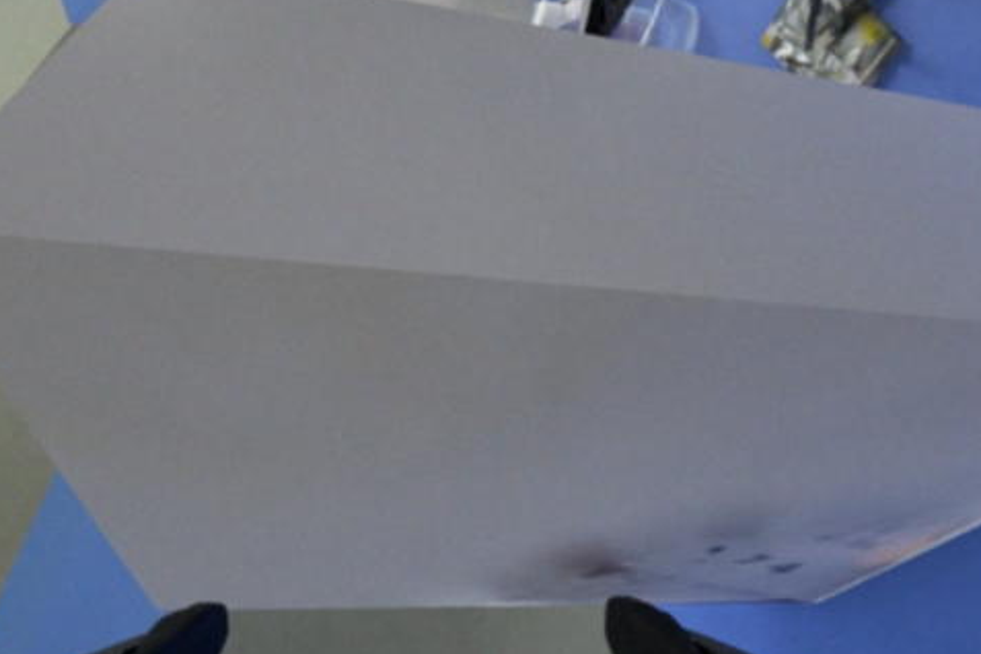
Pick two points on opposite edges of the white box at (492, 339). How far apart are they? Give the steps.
Real span ≈ 20.1 cm
Edge pixels: (492, 16), (492, 606)
Apparent span = 606 - 16 = 590 px
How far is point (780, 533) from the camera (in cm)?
20.0
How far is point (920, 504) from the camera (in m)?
0.188
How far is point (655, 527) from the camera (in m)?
0.189
